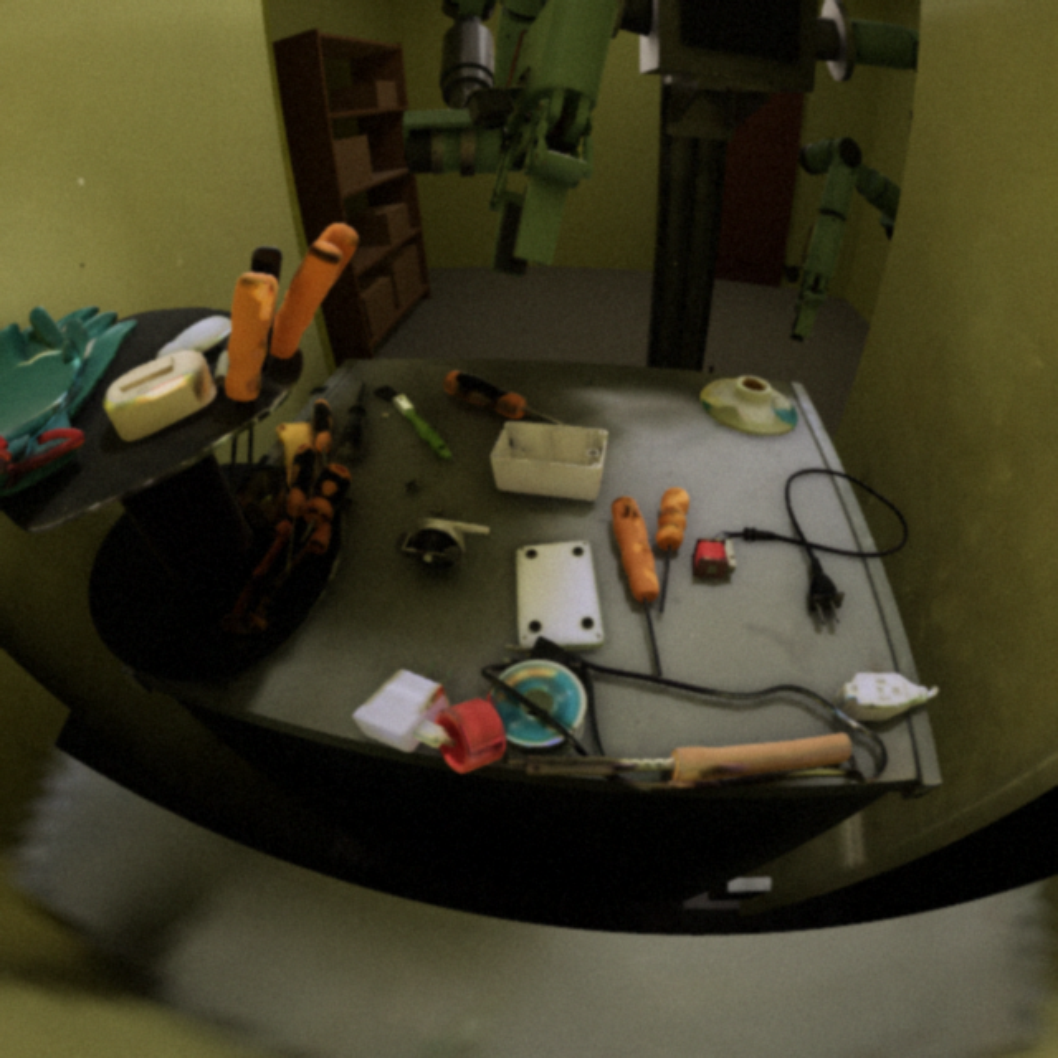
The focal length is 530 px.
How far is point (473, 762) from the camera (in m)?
0.262
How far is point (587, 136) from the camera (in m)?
0.253
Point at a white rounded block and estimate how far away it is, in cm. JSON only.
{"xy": [204, 339], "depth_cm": 27.7}
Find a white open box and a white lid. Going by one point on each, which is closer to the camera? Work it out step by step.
White open box: at (533, 467), depth: about 42.7 cm
White lid: at (543, 577), depth: about 38.4 cm
Comparison: 38.4 < 42.7
Closer: white lid
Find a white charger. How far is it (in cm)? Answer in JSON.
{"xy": [379, 716], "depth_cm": 27.4}
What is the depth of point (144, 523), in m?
0.310
